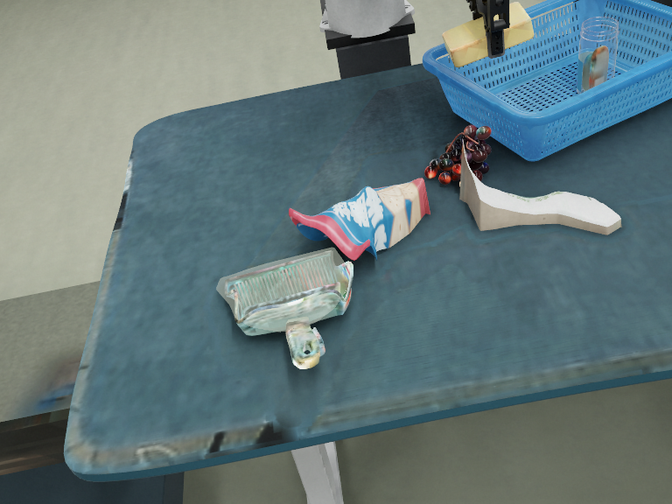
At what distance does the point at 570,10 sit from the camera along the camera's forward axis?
1.147m

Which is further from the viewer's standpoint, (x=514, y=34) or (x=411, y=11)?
(x=411, y=11)

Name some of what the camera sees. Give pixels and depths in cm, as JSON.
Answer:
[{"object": "white packet", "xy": [510, 210], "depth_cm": 89.1}, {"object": "blue basket", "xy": [507, 117], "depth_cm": 91.8}, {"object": "light green dustpan", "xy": [317, 295], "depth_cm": 78.7}, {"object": "yellow sponge", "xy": [462, 50], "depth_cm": 93.0}, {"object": "clear jar", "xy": [601, 67], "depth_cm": 104.0}, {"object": "dark red grapes", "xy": [472, 151], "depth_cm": 94.3}]

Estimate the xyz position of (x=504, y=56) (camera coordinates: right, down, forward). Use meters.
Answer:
(0.266, -0.309, 1.125)

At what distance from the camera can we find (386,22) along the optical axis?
1.341 m

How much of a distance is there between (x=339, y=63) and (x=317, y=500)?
2.777ft

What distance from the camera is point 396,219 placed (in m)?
0.899

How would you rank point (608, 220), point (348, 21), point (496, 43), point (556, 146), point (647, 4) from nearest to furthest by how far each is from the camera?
point (608, 220) → point (496, 43) → point (556, 146) → point (647, 4) → point (348, 21)

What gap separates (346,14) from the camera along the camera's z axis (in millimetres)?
1337

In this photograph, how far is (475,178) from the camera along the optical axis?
0.903 m

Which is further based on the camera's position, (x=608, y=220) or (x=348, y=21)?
(x=348, y=21)

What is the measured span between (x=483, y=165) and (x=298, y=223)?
27.3 centimetres

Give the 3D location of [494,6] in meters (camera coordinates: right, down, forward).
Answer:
(0.193, -0.298, 0.866)

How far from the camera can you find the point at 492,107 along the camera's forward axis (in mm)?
936

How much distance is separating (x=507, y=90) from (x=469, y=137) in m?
0.247

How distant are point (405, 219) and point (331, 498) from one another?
2.308 ft

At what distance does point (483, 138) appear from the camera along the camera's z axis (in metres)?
0.931

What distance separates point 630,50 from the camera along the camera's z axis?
1116 mm
